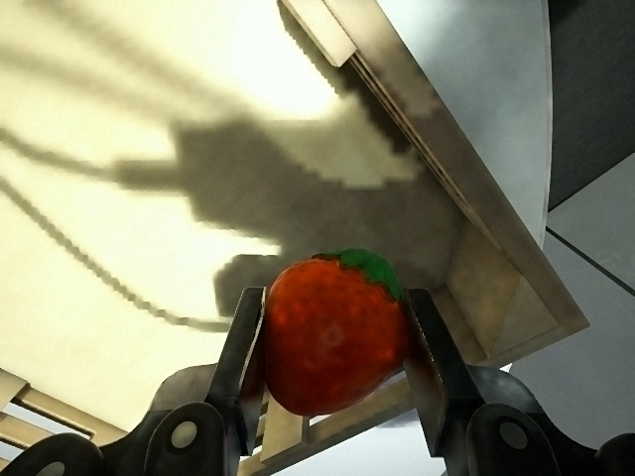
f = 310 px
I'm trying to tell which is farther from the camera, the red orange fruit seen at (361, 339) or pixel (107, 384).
pixel (107, 384)

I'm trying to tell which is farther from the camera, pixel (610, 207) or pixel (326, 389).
pixel (610, 207)

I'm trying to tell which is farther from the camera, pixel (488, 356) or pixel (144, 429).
pixel (488, 356)

